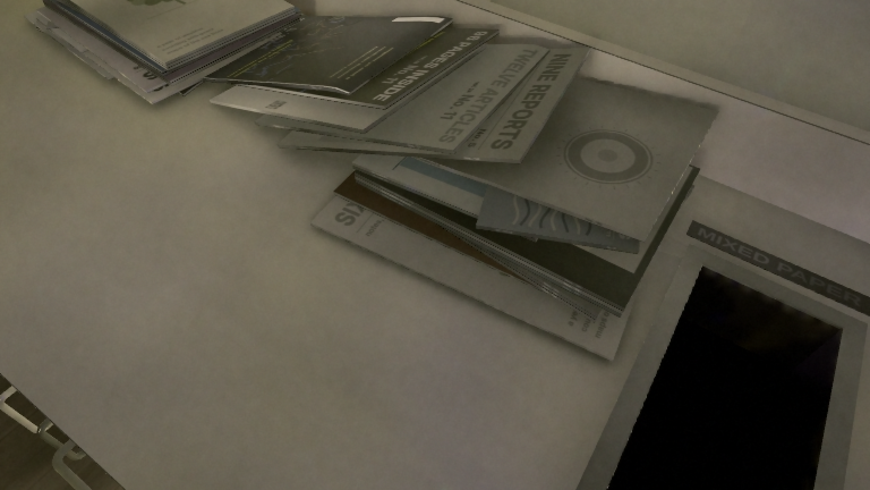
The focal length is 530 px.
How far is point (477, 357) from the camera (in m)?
0.451
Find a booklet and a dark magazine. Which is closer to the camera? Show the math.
Booklet: at (534, 216), depth ≈ 46.5 cm
Dark magazine: at (357, 61), depth ≈ 59.4 cm
Comparison: 46.5 < 59.4
Answer: booklet
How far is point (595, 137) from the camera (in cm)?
52.2
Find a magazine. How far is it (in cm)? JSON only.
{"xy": [525, 119], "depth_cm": 49.2}
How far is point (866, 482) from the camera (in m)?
0.398
